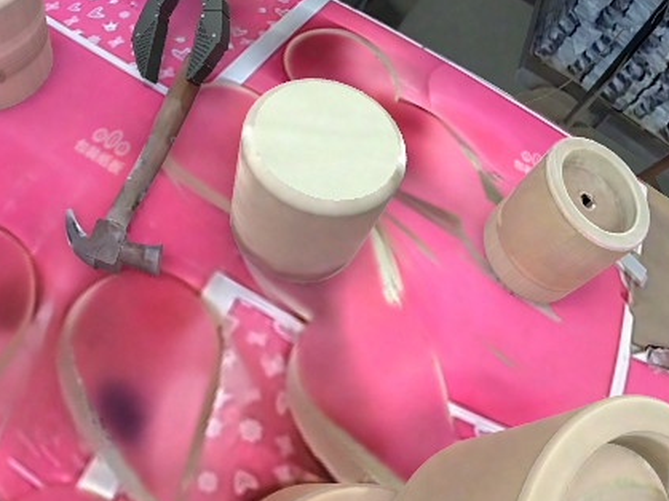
> Do you think point (x=280, y=173) or the beige cylinder at (x=581, y=208) is closer to the camera?
[1] the beige cylinder at (x=581, y=208) [2] point (x=280, y=173)
[2] point (x=280, y=173)
> Point (x=645, y=423) is how far from the camera?
[1] 4 inches [2] 7 inches [3] 13 inches [4] 2 inches
[2] 7 inches
> Estimate the true distance between the beige cylinder at (x=581, y=208) and point (x=526, y=227). [inches] Roughly is fine.
2 inches.
